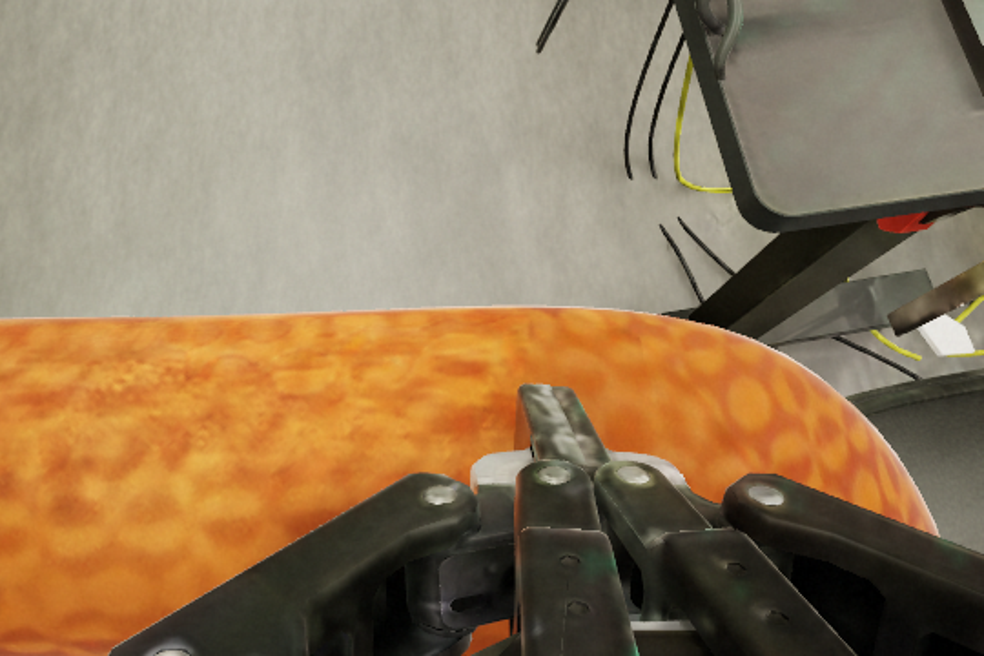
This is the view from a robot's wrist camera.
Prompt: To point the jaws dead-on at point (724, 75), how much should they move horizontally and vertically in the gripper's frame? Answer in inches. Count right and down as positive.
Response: 5.7, -2.5

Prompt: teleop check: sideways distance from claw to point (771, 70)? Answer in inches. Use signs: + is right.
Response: 6.8

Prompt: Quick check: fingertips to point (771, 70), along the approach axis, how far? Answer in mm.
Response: 304

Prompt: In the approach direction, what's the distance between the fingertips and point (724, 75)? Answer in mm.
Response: 299

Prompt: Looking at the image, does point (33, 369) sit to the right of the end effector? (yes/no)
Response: No.

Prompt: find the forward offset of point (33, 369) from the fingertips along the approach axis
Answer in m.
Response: 0.009

